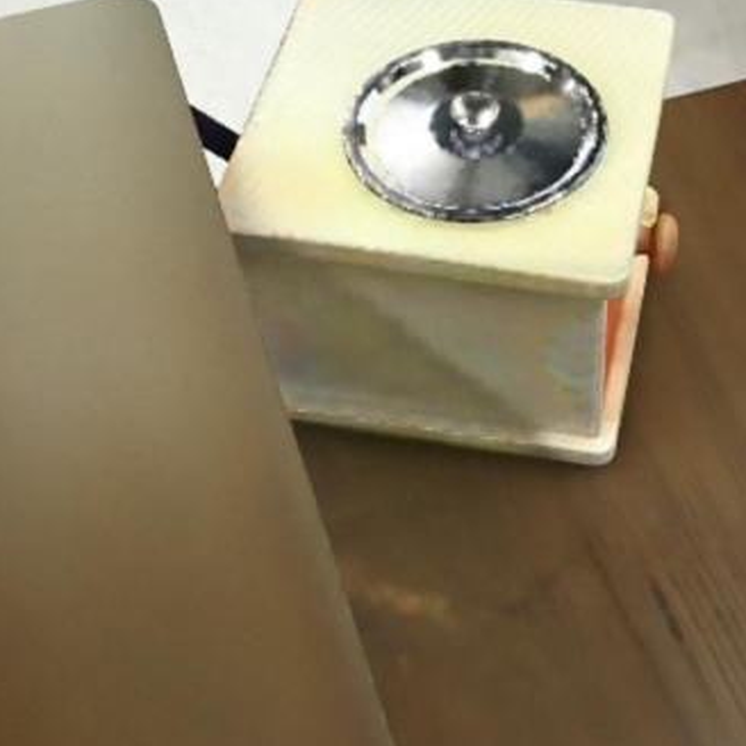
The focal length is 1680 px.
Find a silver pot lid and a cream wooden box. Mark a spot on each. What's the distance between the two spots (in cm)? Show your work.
Silver pot lid: pixel (471, 162), depth: about 60.8 cm
Cream wooden box: pixel (428, 365), depth: about 63.5 cm
Offset across the image: about 7.7 cm
Depth offset = 63.5 - 60.8 = 2.7 cm
Straight-line distance = sqrt(offset across the image^2 + depth offset^2) = sqrt(7.7^2 + 2.7^2) = 8.2 cm
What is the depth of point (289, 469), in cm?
49.7
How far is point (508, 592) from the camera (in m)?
0.615
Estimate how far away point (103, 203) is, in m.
0.575
